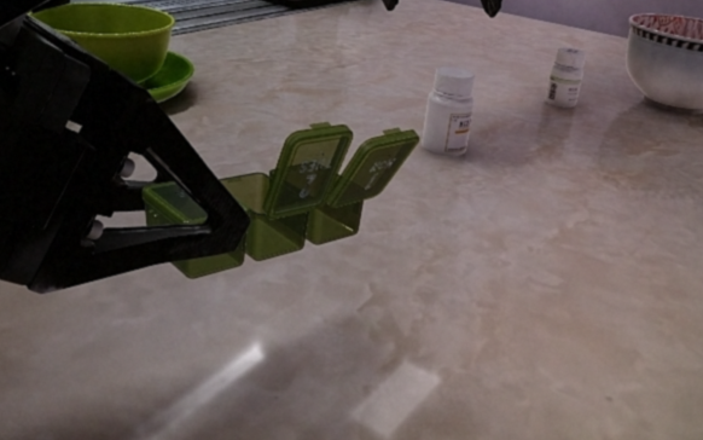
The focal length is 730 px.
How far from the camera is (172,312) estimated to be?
13.05 inches

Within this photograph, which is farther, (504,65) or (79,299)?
(504,65)

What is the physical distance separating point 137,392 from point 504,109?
46.3cm

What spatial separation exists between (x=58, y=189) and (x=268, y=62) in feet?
1.791

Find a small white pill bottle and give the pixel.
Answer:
[563,85]

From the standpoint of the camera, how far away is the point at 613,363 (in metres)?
0.328

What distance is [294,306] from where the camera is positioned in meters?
0.345

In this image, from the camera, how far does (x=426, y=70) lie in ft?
2.454

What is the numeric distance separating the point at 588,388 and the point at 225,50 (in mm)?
552

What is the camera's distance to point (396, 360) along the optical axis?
31.5cm

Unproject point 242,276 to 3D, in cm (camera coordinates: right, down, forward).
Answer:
(-5.5, 2.8, 36.4)

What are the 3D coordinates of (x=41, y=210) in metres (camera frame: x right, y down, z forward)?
(-0.083, -0.002, 0.195)

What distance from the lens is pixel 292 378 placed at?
0.298m

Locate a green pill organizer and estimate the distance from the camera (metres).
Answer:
(283, 224), 0.290 metres

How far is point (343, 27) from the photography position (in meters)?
0.894

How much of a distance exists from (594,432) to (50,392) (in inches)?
8.36

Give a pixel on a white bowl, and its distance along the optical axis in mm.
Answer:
(664, 85), 668 mm

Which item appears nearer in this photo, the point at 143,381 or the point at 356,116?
the point at 143,381

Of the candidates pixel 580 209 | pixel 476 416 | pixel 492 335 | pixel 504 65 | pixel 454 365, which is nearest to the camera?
pixel 476 416

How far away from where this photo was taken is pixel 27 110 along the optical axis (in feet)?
0.601
